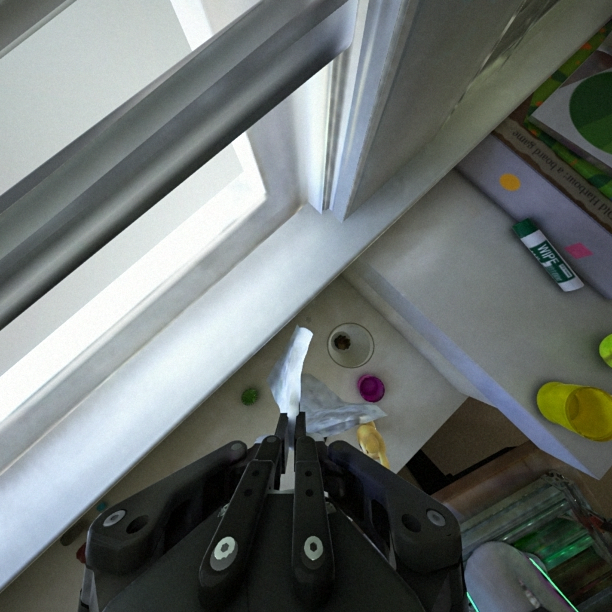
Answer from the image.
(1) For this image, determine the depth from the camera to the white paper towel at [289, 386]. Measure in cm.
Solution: roughly 16.6 centimetres
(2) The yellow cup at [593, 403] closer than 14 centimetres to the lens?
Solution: no
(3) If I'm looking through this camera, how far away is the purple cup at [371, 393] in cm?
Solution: roughly 44.3 centimetres
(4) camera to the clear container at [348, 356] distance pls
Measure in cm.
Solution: roughly 42.4 centimetres
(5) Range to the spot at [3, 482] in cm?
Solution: roughly 18.2 centimetres
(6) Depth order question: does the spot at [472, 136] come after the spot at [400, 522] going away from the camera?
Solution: yes
